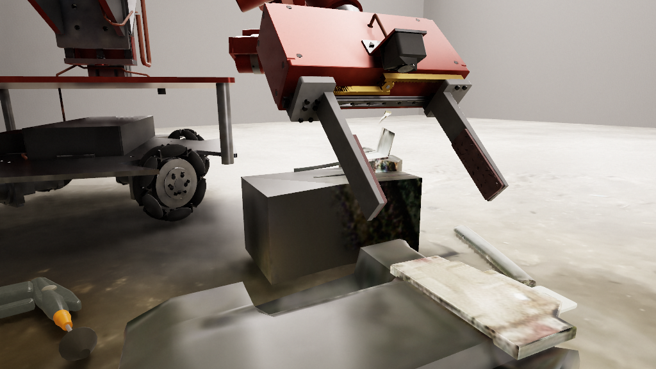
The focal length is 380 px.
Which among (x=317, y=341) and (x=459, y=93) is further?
(x=459, y=93)

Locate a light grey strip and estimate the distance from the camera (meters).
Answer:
(503, 261), 0.521 meters

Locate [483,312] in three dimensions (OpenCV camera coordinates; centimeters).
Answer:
(8.5, 7.0, 20.9)

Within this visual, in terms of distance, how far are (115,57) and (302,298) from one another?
869 millimetres

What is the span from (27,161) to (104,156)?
0.387ft

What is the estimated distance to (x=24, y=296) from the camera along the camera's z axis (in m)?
0.441

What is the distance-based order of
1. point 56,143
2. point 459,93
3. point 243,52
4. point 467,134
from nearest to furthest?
1. point 467,134
2. point 459,93
3. point 243,52
4. point 56,143

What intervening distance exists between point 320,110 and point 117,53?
839 millimetres

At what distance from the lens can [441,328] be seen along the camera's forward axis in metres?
0.203

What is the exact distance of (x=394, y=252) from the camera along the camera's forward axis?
0.312 meters

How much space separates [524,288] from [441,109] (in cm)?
15.3

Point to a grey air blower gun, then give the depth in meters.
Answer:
(45,289), 0.445 meters

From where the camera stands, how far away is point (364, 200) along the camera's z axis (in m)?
0.238

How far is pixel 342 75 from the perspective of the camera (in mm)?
282

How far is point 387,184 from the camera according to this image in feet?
1.665

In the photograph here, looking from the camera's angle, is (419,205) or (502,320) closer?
(502,320)

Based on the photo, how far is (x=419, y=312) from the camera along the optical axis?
22.0 centimetres

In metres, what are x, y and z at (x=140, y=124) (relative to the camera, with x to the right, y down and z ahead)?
(-0.431, -0.138, 0.879)

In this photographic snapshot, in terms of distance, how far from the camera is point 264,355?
0.190m
